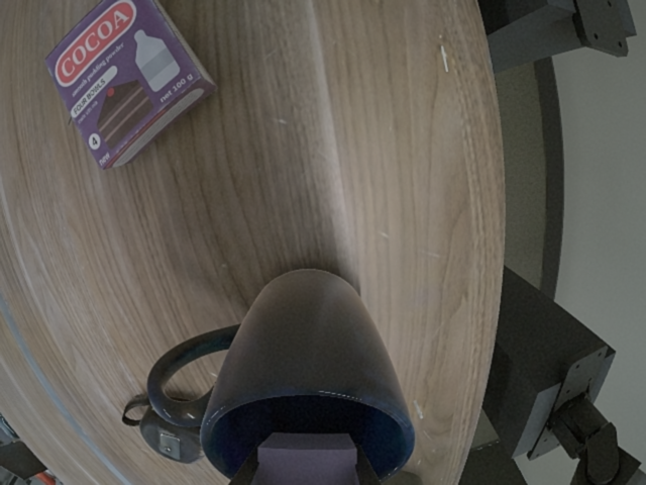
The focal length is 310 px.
need to line the fingers up with the purple package, which way, left or right? Answer in JSON.
Answer: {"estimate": "left"}
Along the line the hand is pointing, how far ahead of the fingertips does the purple package lie? [meters] Answer in JSON.
Answer: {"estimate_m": 0.015}
In this wrist-cam shot, should you move up or down to point straight at the purple package? Answer in JSON.
Answer: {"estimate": "up"}
